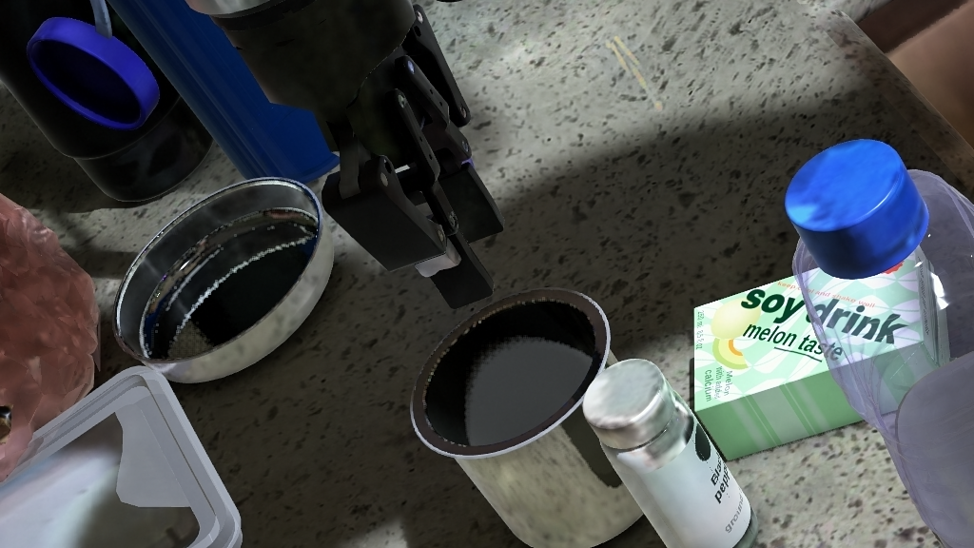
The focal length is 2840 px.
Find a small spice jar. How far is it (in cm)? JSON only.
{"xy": [672, 462], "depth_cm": 119.4}
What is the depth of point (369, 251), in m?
1.192
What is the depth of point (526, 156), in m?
1.516
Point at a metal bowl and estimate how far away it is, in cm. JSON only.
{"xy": [190, 327], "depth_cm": 155.4}
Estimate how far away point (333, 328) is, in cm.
149.5
